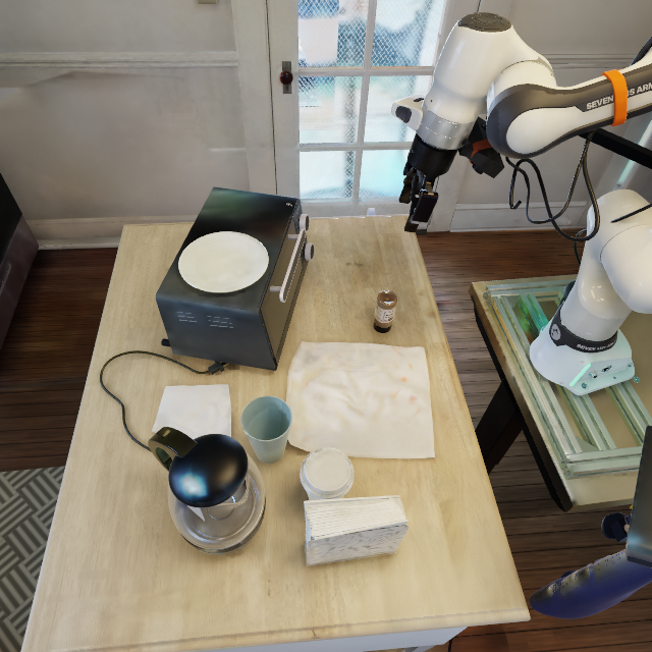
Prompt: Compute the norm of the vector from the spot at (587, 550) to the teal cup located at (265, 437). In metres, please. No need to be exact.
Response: 1.38 m

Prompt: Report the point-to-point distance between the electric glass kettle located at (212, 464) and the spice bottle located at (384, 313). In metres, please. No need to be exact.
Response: 0.54 m

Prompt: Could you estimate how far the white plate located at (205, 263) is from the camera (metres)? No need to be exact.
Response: 1.02 m

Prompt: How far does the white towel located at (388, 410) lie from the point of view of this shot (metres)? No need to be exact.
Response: 1.06 m

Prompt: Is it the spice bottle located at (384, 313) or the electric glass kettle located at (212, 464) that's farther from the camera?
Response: the spice bottle

